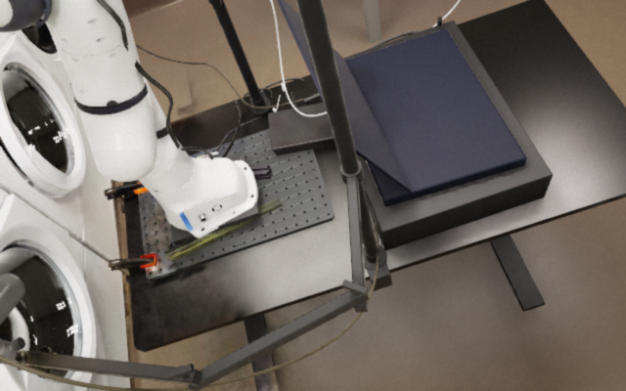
Query: For this image, is the camera closer to the navy rectangular slab at (436,117) or not, when compared with the washer door at (39,100)?
Result: yep
Query: I want to know how far pixel (453,177) is from the camera. Answer in metres. Reply in plain English.
Result: Along the camera's viewing axis, pixel (453,177) is 1.04 metres out.
Query: Pixel (275,208) or pixel (596,277): which one is nearer the camera? Reply in plain English.
Result: Between pixel (275,208) and pixel (596,277), the one closer to the camera is pixel (275,208).
Query: How far is pixel (582,56) from where the picture was taken in metres? Reply in plain English.
Result: Looking through the camera, pixel (582,56) is about 1.26 metres away.
Query: In this picture, how far from the camera is pixel (624,350) in metres? Reply in plain English.
Result: In this image, the depth of pixel (624,350) is roughly 1.61 metres.
Query: From where this photo was taken, how far away is pixel (470,292) in metres? Reply in plain English.
Result: From where the picture was taken, pixel (470,292) is about 1.79 metres away.
Query: I need to know if pixel (470,328) is closer than 0.8 metres to the camera.
Result: nope
Query: How far is it from pixel (582,56) over to the washer door at (39,100) in metres? Reply in plain English.
Result: A straight line from pixel (582,56) to the washer door at (39,100) would be 1.78 metres long.
